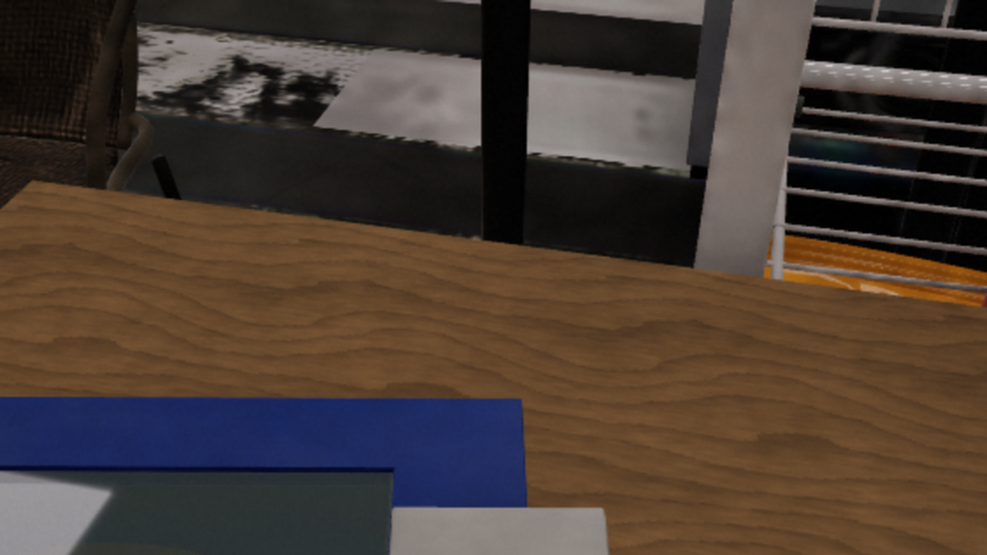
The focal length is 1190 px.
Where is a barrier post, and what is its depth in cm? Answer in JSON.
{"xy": [508, 123], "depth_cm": 152.9}
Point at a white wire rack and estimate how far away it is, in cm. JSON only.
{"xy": [754, 57], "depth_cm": 23.1}
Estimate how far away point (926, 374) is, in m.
0.211
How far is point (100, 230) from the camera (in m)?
0.249
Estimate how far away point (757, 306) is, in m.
0.227
